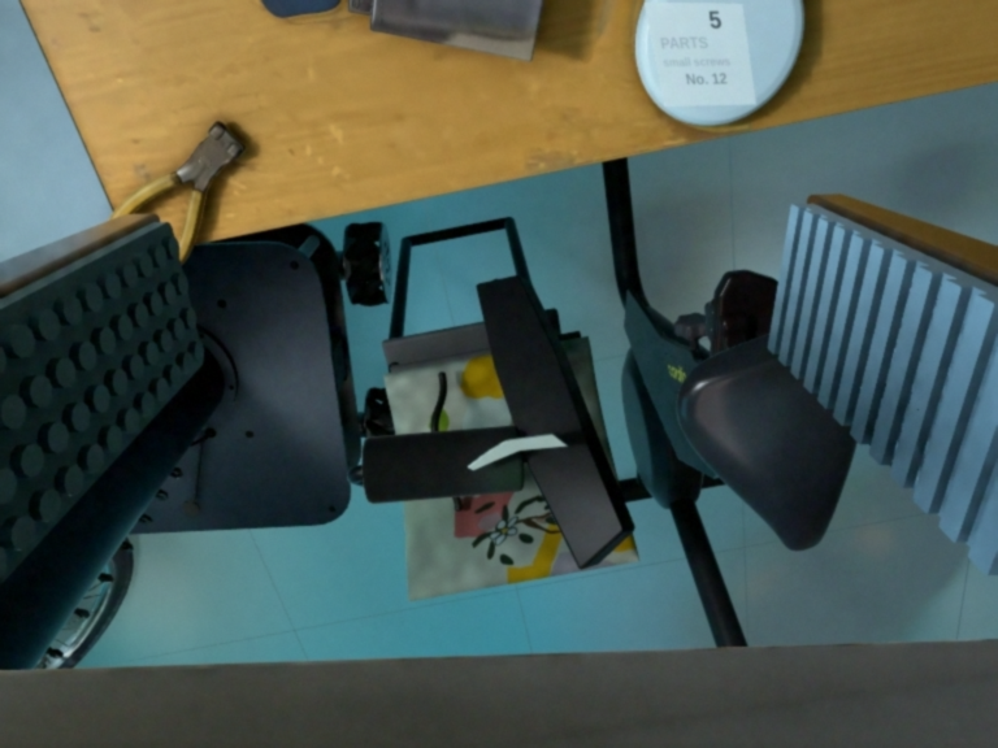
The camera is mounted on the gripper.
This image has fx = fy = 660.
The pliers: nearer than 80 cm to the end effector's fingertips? Yes
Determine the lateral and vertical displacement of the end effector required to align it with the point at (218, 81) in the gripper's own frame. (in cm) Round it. 14 cm to the left, 2 cm up
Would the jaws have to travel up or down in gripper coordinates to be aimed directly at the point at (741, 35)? Up
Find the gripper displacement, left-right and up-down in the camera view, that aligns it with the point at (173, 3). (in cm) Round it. 16 cm to the left, 5 cm up
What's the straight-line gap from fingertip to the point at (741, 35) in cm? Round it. 32 cm
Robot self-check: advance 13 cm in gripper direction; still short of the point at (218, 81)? Yes
